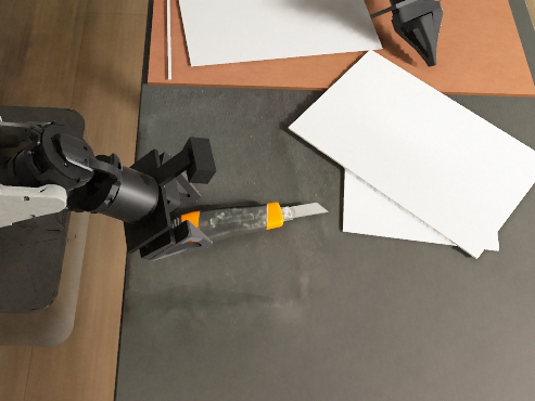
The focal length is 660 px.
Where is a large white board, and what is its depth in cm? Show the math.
Position in the image: (436, 170)
Edge pixels: (333, 85), (513, 210)
Apparent span = sqrt((513 - 333)^2 + (210 - 85)^2) = 219 px
Actual span: about 29.9 cm
Distance from the camera = focal length * actual span / apparent span = 660 * 29.9 / 219 = 90.1 cm
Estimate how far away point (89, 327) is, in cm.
148.8
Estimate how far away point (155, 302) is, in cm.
77.1
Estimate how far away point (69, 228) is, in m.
1.346
